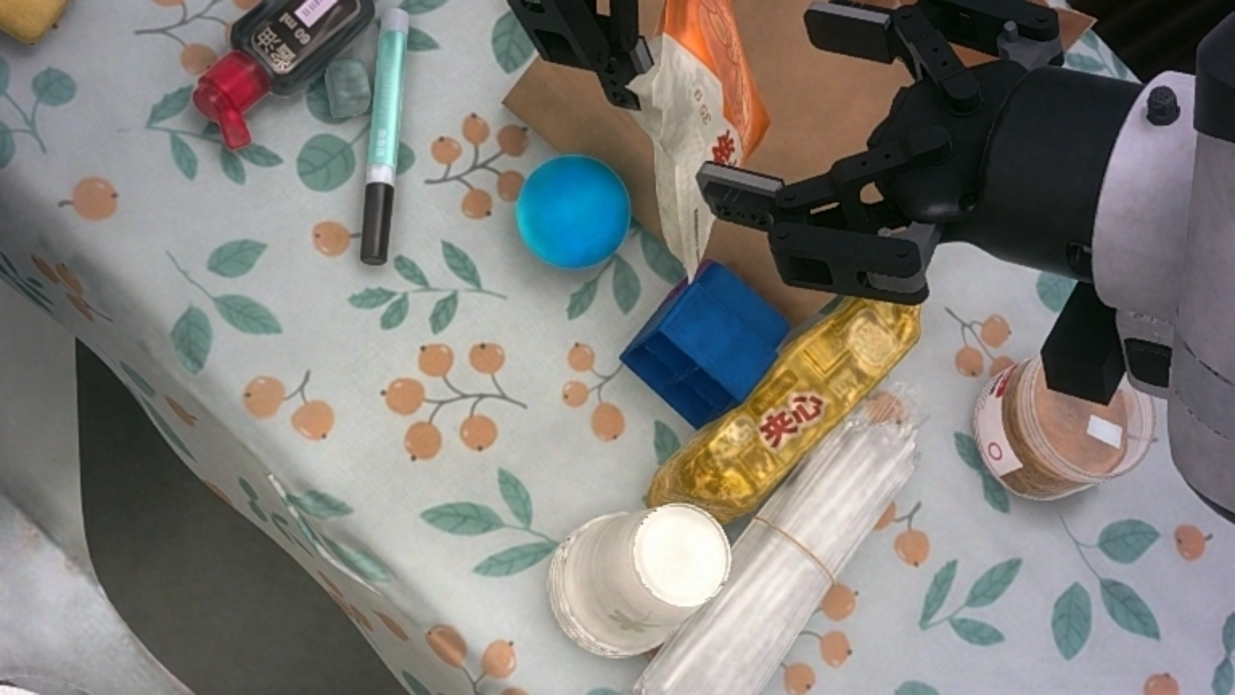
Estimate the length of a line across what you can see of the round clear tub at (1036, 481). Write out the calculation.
True size: about 7.9 cm
Edge pixels: (997, 375), (1050, 500)
Apparent size = sqrt((1050 - 997)^2 + (500 - 375)^2) = 136 px
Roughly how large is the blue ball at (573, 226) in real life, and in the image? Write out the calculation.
True size: about 6.2 cm
Edge pixels: (573, 154), (573, 268)
Apparent size = 268 - 154 = 114 px
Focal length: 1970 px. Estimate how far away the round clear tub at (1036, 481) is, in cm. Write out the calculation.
Depth = focal length * true size / apparent size = 1970 * 7.9 / 136 = 114.4 cm
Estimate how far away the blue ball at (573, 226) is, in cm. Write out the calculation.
Depth = focal length * true size / apparent size = 1970 * 6.2 / 114 = 107.1 cm
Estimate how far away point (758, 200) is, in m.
0.758
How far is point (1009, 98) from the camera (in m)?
0.713
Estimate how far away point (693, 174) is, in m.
0.796
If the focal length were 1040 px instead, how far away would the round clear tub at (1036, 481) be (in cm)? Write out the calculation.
Depth = focal length * true size / apparent size = 1040 * 7.9 / 136 = 60.4 cm
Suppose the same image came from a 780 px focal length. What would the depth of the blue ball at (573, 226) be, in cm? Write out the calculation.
Depth = focal length * true size / apparent size = 780 * 6.2 / 114 = 42.4 cm
